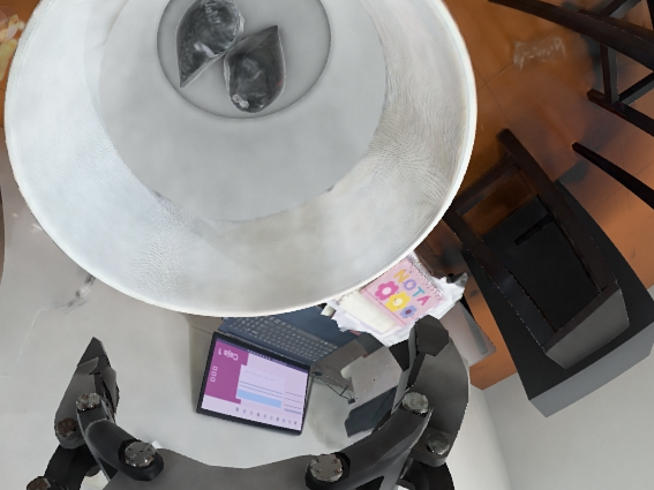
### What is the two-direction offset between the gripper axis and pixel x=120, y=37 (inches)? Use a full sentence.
In the tool frame, pointing the fingers straight at pixel x=120, y=37 calls for a shift of 6.1in left and 7.4in up.

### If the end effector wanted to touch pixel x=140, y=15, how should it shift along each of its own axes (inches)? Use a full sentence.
In the end effector's own frame, reaching pixel x=140, y=15 takes a move of 5.8in left, 8.7in up and 10.9in forward.

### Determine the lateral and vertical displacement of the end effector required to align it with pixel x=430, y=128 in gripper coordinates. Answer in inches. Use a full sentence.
To line the gripper up with pixel x=430, y=128 in its own frame, it should move 4.8in right and 3.5in up.

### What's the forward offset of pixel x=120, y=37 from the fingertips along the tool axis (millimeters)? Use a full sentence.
The approach depth from the fingertips to pixel x=120, y=37 is about 239mm.

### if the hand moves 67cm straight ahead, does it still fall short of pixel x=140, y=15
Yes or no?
No.

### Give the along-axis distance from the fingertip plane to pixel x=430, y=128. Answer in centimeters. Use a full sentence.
Along the gripper's pointing direction, pixel x=430, y=128 lies ahead of the fingertips by 14.3cm.

